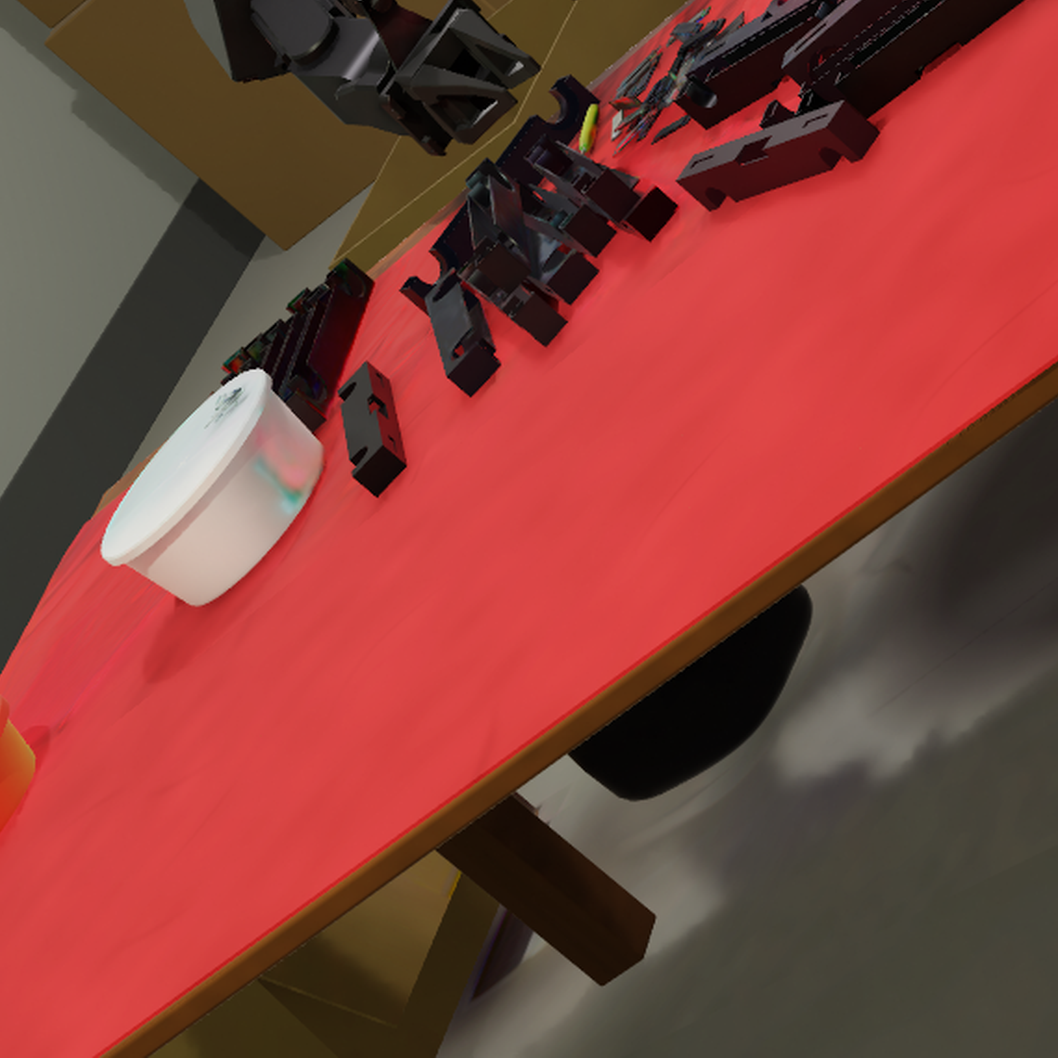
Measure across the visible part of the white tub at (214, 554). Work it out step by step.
Real size ≈ 14.1 cm
Edges: (168, 590), (306, 428)
Size in pixels = sqrt((306 - 168)^2 + (590 - 428)^2) = 213 px
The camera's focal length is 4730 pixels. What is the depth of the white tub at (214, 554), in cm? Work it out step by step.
Depth = focal length * real size / size in pixels = 4730 * 14.1 / 213 = 313.1 cm
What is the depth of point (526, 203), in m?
3.14
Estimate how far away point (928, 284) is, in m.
2.46
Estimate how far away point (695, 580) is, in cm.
242.6
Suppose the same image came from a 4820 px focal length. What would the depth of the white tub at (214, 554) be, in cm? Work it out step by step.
Depth = focal length * real size / size in pixels = 4820 * 14.1 / 213 = 319.1 cm
